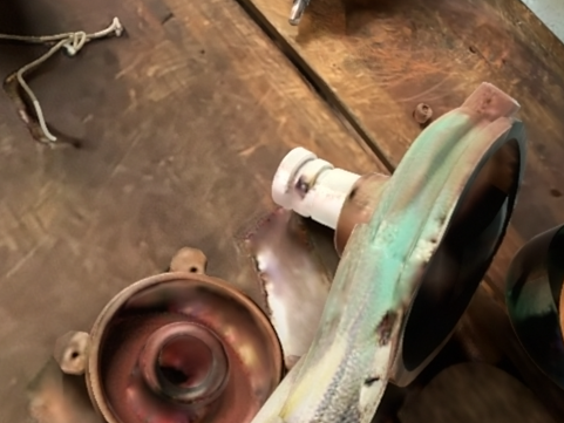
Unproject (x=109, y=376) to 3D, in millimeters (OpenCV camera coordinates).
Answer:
(-118, 113, 387)

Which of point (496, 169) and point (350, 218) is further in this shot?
point (496, 169)

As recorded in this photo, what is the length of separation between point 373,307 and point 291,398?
0.072 m

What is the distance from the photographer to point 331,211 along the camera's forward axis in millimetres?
446

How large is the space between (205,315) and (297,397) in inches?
4.78

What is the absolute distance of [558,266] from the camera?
22.67 inches

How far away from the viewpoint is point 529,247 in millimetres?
526

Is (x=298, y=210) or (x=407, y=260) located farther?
(x=298, y=210)

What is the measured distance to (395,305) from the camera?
0.334m

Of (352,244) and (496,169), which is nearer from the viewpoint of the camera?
(352,244)

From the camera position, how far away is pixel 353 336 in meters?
0.330

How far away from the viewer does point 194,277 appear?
417mm

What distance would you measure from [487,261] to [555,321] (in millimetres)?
67

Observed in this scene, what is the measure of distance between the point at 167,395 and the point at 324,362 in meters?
0.117

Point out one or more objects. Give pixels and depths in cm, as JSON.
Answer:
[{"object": "reddish-brown motor end cover", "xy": [167, 376], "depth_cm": 40.4}]

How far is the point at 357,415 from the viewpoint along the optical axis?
0.320 m

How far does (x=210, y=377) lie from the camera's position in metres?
0.394

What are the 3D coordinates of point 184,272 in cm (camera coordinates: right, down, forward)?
(-7.2, 4.6, 42.4)
